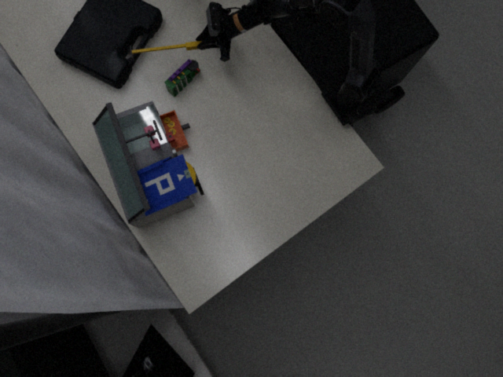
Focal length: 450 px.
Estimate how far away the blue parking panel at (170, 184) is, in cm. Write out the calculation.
Real size ≈ 9.3 cm
Edges: (162, 164), (175, 197)
Apparent size = √((175 - 162)² + (197 - 164)²) = 35 px
Distance = focal length · real size / apparent size = 450 · 9.3 / 35 = 119.6 cm
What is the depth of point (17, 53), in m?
1.351
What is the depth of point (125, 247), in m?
1.064
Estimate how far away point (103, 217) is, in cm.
103.9
